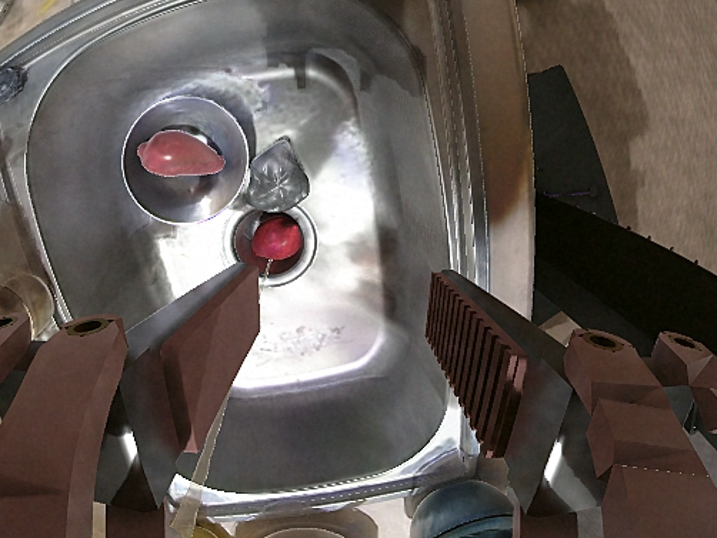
Q: how much do i slide the jaws over and up or down so they're lined up on the red sweet potato located at 163,151
Measure in mm.
A: 170mm left / 78mm up
Q: Determine if the end effector, advanced 400mm along its pointing direction, would still be short of the red sweet potato located at 163,151.
A: no
Q: How much should the claw move across and up or down to aim at the surface at 432,535, in mm?
A: 85mm right / 293mm down
